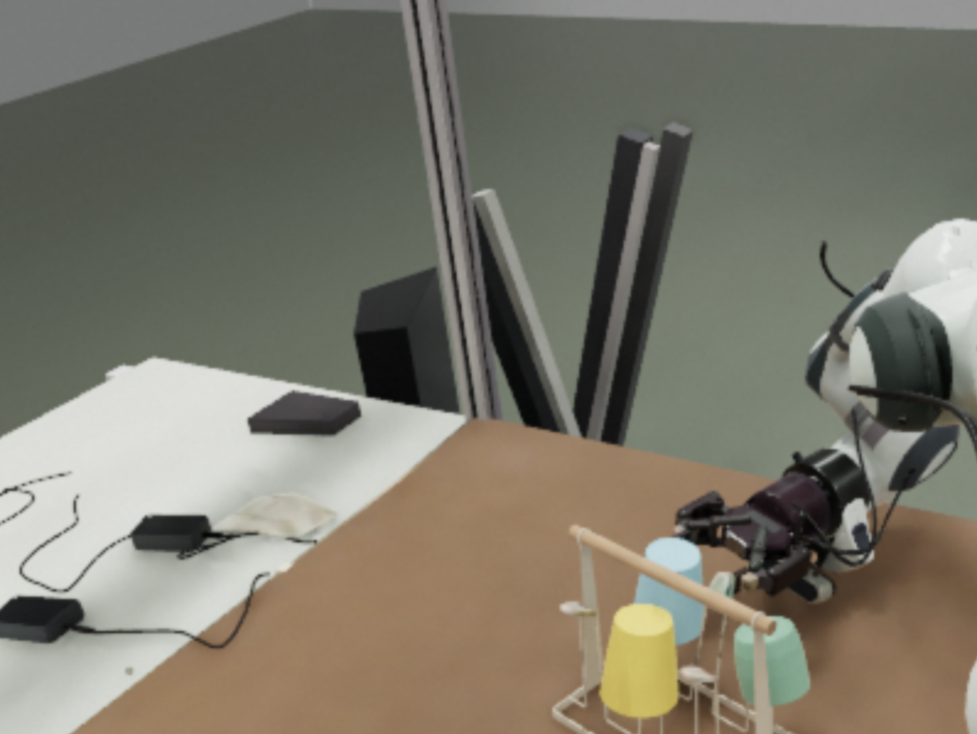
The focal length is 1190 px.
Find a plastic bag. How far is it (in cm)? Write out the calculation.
Location: (308, 511)
Edge pixels: (231, 515), (335, 515)
Size in pixels = 335 - 231 = 104 px
True size: about 14.0 cm
Distance = focal length * true size / size in pixels = 1190 * 14.0 / 104 = 160.2 cm
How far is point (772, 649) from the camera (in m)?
1.065
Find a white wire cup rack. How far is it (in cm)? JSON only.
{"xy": [587, 541], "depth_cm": 111.7}
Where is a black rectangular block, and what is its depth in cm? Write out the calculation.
Location: (327, 423)
Edge pixels: (257, 411), (360, 415)
Size in pixels = sqrt((360 - 257)^2 + (415 - 411)^2) = 103 px
True size: about 15.1 cm
Distance = focal length * true size / size in pixels = 1190 * 15.1 / 103 = 174.5 cm
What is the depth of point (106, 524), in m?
1.581
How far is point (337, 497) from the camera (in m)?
1.601
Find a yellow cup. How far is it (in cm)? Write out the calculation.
Location: (639, 661)
Edge pixels: (638, 604), (638, 716)
Size in pixels = 716 - 604 = 112 px
True size: about 10.1 cm
Distance = focal length * true size / size in pixels = 1190 * 10.1 / 112 = 107.3 cm
